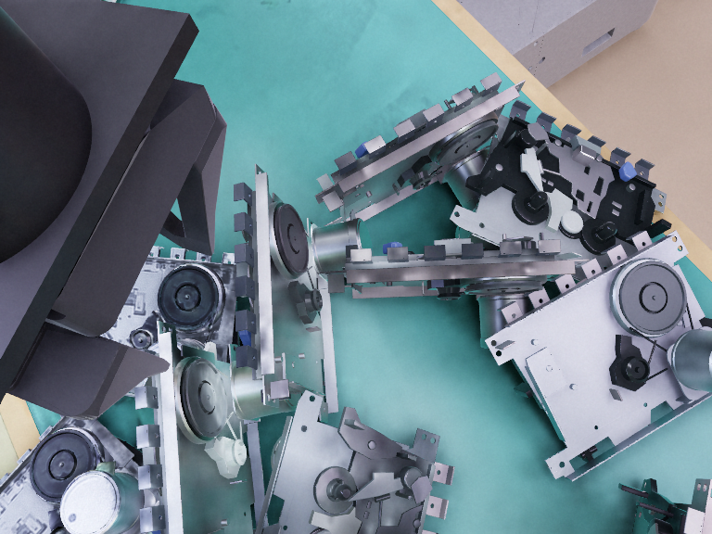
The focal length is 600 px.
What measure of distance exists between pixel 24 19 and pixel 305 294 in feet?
0.648

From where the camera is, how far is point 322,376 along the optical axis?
0.342 m

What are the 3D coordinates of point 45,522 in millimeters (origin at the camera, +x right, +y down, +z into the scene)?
(-169, 139, 329)

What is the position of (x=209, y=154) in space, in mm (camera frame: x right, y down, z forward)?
(-41, -31, 168)

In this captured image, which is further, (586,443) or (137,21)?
(586,443)

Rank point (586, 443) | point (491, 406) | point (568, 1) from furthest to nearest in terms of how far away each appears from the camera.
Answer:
point (568, 1)
point (491, 406)
point (586, 443)

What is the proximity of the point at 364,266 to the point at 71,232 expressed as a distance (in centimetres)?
17.0

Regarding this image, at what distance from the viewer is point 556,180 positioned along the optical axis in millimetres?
342

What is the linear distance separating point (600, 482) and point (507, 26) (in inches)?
35.47

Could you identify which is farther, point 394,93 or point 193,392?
point 394,93

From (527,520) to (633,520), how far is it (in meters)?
0.053

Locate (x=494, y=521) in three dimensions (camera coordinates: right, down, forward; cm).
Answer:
(7.2, 13.3, 31.4)

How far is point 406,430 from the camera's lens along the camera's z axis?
1.101 ft

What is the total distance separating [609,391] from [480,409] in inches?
2.66

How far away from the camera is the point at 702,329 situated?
0.309m

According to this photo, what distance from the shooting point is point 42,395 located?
14.6cm

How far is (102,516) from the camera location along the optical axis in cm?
28.9

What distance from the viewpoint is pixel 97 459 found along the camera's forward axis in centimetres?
33.1

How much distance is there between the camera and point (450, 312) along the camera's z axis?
35.7cm

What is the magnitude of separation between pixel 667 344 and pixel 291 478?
207 mm

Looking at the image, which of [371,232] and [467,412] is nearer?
[467,412]

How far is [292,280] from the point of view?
0.328 meters

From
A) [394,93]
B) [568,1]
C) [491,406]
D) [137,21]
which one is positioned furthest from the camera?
[568,1]
